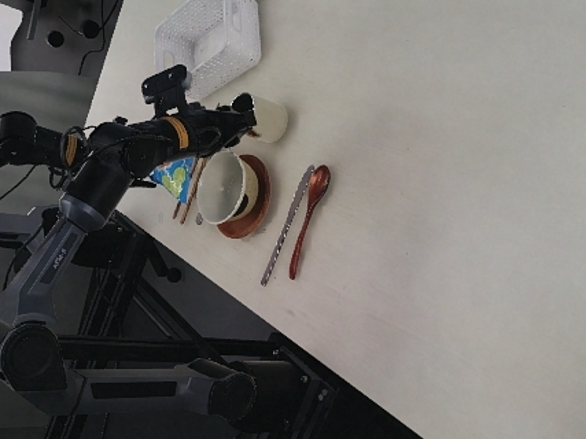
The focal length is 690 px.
Prompt: The metal table knife located at (299, 191): more than 50 centimetres from the lens or not? Yes or no?
Response: yes

Prompt: What's the difference between how far the spot at pixel (69, 434) is and how far the bowl located at (221, 196) is from the camera? Answer in centimeters. Number only.
Response: 28.8

Prompt: Let me know the depth of the reddish brown wooden spoon located at (323, 176). Answer in centimeters. Number only.
Response: 106.2

Prompt: Which is the far one, the white basket located at (217, 47) or the spot at pixel (379, 199)?
Response: white basket located at (217, 47)

Prompt: How far away from the viewer does the spot at pixel (28, 273) sit? Answer in centimeters. Number only.
Response: 72.7

